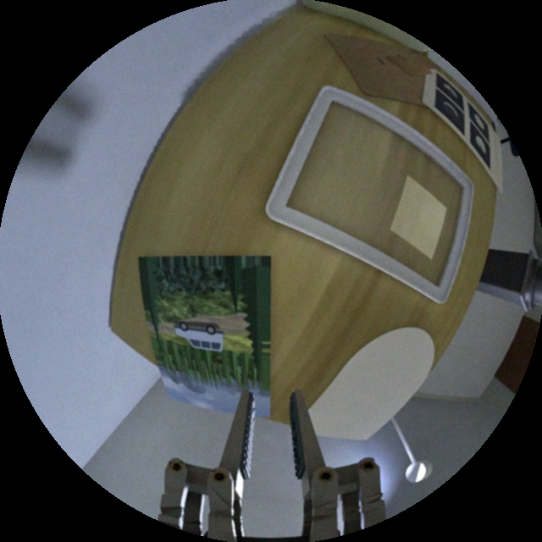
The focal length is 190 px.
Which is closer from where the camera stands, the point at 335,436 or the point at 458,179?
the point at 458,179

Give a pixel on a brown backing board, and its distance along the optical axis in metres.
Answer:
[373,85], 0.122 metres

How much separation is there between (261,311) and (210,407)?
0.169 m

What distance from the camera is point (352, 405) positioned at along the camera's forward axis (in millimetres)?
185

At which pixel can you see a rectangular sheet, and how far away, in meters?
[209,352], 0.186 meters

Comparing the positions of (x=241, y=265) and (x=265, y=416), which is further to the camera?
(x=265, y=416)

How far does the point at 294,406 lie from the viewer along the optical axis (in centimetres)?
8.9

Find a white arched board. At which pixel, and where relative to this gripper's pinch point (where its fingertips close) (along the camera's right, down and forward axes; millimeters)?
[357, 396], offset (108, 72, 82)

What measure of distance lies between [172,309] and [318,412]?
21.7 centimetres

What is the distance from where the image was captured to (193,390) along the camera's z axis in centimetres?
19.9

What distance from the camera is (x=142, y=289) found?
0.595ft

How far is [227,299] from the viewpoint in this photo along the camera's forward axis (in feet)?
0.571

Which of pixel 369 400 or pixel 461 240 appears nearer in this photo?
pixel 461 240

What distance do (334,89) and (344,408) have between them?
0.375m

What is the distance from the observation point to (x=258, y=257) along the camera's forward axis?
0.543ft

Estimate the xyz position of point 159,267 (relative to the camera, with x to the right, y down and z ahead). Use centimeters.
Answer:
(-11.7, -0.4, 17.5)

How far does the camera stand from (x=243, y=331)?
0.584 feet

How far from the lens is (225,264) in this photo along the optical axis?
16.9 centimetres

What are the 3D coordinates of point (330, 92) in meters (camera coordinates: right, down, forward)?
(0.063, -0.187, 0.128)

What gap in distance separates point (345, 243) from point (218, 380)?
0.203 m
